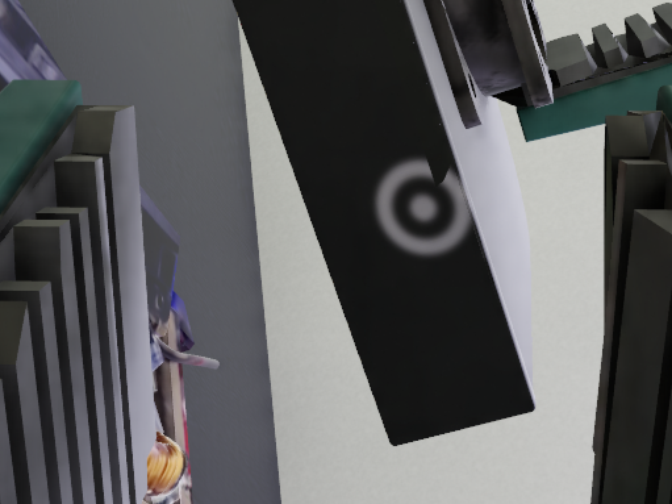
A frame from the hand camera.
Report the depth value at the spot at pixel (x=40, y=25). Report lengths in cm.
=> 62.2 cm or so.
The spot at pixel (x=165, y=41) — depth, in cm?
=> I'd estimate 81.1 cm.
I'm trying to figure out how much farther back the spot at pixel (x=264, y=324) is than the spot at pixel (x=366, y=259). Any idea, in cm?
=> That's about 72.2 cm.
